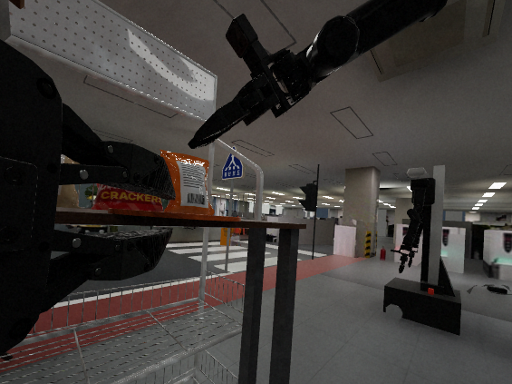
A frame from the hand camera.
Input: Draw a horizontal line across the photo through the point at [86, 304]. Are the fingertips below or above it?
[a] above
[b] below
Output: a
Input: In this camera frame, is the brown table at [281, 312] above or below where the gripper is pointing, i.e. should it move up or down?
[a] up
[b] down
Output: b
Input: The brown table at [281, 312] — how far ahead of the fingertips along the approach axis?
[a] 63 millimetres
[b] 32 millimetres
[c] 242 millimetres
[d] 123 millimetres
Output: c
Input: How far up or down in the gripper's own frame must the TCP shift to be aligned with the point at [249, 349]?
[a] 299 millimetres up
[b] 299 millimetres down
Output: b
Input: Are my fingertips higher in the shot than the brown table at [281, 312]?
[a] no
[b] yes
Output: b
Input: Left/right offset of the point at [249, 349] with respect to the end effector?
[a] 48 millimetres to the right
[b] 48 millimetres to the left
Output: a
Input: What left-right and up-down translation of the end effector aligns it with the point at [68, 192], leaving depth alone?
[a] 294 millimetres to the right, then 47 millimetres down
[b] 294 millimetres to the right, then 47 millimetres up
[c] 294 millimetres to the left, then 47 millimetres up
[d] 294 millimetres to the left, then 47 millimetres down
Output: c
